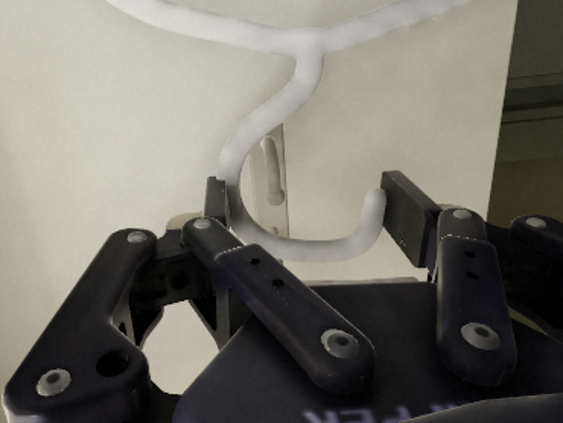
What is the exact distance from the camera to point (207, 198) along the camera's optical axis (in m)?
0.14

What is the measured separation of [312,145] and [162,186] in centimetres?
7.8

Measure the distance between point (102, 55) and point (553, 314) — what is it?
18.8 centimetres

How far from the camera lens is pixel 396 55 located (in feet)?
0.63

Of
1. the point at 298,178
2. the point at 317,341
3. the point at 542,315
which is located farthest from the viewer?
the point at 298,178

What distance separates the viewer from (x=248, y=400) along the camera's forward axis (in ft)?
0.24

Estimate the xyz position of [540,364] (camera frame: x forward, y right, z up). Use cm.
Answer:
(8.5, 4.6, -2.7)

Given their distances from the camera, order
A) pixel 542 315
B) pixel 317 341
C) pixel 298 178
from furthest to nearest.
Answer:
pixel 298 178 → pixel 542 315 → pixel 317 341

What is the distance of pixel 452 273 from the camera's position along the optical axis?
0.10 meters

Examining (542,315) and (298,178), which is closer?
(542,315)

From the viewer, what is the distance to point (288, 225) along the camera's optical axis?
22.6 cm

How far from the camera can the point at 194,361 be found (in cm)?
26.3

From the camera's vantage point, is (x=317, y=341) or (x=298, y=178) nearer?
(x=317, y=341)

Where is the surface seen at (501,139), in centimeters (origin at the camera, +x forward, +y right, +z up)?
(124.5, 60.9, 21.1)

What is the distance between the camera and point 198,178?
0.678 feet

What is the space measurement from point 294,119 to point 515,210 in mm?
1387

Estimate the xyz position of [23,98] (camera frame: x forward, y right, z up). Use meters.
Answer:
(0.176, -0.119, 0.052)

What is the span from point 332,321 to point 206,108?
5.36 inches

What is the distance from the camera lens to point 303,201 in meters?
0.22

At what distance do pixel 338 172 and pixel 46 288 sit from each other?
17.2cm

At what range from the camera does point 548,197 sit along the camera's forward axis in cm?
138.4

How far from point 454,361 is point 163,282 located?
7.3 cm
